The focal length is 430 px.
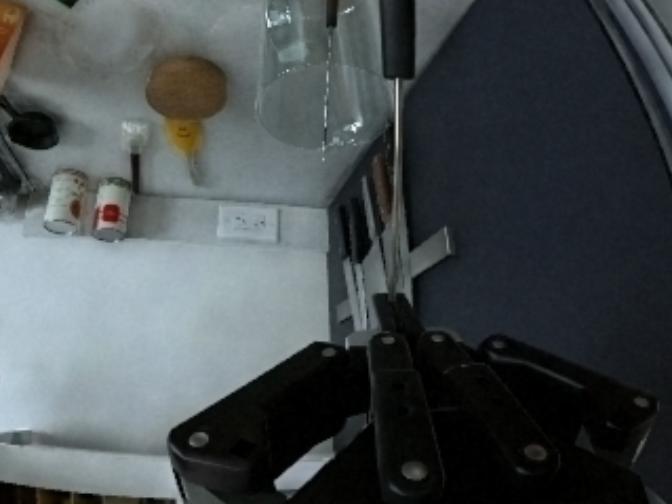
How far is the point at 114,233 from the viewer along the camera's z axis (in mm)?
755

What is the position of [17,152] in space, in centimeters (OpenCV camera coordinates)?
(-58.8, -19.4, 63.3)

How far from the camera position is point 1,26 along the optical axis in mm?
335

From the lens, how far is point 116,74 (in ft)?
1.68

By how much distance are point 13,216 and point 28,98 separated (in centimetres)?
37.6

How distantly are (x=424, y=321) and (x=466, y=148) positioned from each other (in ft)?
0.71

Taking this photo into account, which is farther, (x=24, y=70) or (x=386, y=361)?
(x=24, y=70)

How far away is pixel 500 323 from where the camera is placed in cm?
39.2

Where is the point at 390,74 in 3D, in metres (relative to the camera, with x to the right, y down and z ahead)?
(0.018, -0.058, 0.132)

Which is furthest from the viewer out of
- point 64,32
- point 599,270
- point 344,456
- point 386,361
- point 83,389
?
point 83,389

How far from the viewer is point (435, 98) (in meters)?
0.53

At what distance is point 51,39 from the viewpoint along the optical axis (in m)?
0.42

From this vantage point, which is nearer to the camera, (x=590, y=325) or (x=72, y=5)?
(x=590, y=325)

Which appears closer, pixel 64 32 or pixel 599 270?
pixel 599 270

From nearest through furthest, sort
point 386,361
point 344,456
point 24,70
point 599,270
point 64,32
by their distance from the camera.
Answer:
1. point 344,456
2. point 386,361
3. point 599,270
4. point 64,32
5. point 24,70

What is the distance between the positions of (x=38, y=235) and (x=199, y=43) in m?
0.57

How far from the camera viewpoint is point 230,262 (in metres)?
0.89

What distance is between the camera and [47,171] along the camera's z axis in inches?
27.97

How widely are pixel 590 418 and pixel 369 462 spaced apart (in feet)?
0.20

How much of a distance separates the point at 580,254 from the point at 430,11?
1.113 feet

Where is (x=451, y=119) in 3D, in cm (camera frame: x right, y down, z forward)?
(14.2, -16.1, 49.5)

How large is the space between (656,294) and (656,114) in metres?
0.12

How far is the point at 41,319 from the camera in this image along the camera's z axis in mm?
713
